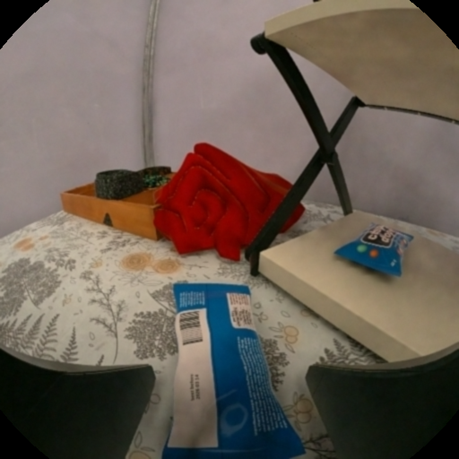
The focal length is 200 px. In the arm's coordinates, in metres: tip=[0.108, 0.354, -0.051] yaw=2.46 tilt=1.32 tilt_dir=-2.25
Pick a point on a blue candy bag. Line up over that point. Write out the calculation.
Blue candy bag: at (212, 324)
Spot straight below the gripper: (232, 377)
Gap right in the image ≈ -0.013 m
Gap up in the image ≈ 0.036 m
Image right, in the arm's axes = (cos(yaw), sin(yaw)) = (cos(2.46), sin(2.46)) = (-0.777, 0.630)
Image up, in the arm's axes = (-sin(yaw), cos(yaw)) = (-0.630, -0.777)
Move = gap right × image right + gap up × image up = -0.013 × (-0.777, 0.630) + 0.036 × (-0.630, -0.777) = (-0.013, -0.036) m
New position = tip + move = (0.108, 0.354) + (-0.013, -0.036) = (0.095, 0.318) m
Length of the move = √((-0.013)² + (-0.036)²) = 0.038 m
Lined up already (within 0.02 m)? 0.038 ≥ 0.02, so no
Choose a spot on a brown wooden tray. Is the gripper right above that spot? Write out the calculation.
Brown wooden tray: at (80, 203)
Spot straight below the gripper: (232, 377)
Gap right in the image ≈ -0.304 m
Gap up in the image ≈ 0.273 m
Image right, in the arm's axes = (cos(yaw), sin(yaw)) = (cos(2.46), sin(2.46)) = (-0.777, 0.630)
Image up, in the arm's axes = (-sin(yaw), cos(yaw)) = (-0.630, -0.777)
Move = gap right × image right + gap up × image up = -0.304 × (-0.777, 0.630) + 0.273 × (-0.630, -0.777) = (0.064, -0.404) m
New position = tip + move = (0.108, 0.354) + (0.064, -0.404) = (0.172, -0.050) m
Length of the move = √(0.064² + (-0.404)²) = 0.409 m
Lined up (within 0.02 m)? 0.409 ≥ 0.02, so no
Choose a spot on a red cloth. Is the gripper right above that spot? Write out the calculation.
Red cloth: at (236, 196)
Spot straight below the gripper: (232, 377)
Gap right in the image ≈ 0.006 m
Gap up in the image ≈ 0.203 m
Image right, in the arm's axes = (cos(yaw), sin(yaw)) = (cos(2.46), sin(2.46)) = (-0.777, 0.630)
Image up, in the arm's axes = (-sin(yaw), cos(yaw)) = (-0.630, -0.777)
Move = gap right × image right + gap up × image up = 0.006 × (-0.777, 0.630) + 0.203 × (-0.630, -0.777) = (-0.133, -0.154) m
New position = tip + move = (0.108, 0.354) + (-0.133, -0.154) = (-0.025, 0.200) m
Length of the move = √((-0.133)² + (-0.154)²) = 0.203 m
Lined up (within 0.02 m)? 0.203 ≥ 0.02, so no
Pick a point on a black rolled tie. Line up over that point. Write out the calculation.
Black rolled tie: at (125, 186)
Spot straight below the gripper: (232, 377)
Gap right in the image ≈ -0.170 m
Gap up in the image ≈ 0.247 m
Image right, in the arm's axes = (cos(yaw), sin(yaw)) = (cos(2.46), sin(2.46)) = (-0.777, 0.630)
Image up, in the arm's axes = (-sin(yaw), cos(yaw)) = (-0.630, -0.777)
Move = gap right × image right + gap up × image up = -0.170 × (-0.777, 0.630) + 0.247 × (-0.630, -0.777) = (-0.024, -0.299) m
New position = tip + move = (0.108, 0.354) + (-0.024, -0.299) = (0.084, 0.055) m
Length of the move = √((-0.024)² + (-0.299)²) = 0.300 m
Lined up already (within 0.02 m)? 0.300 ≥ 0.02, so no
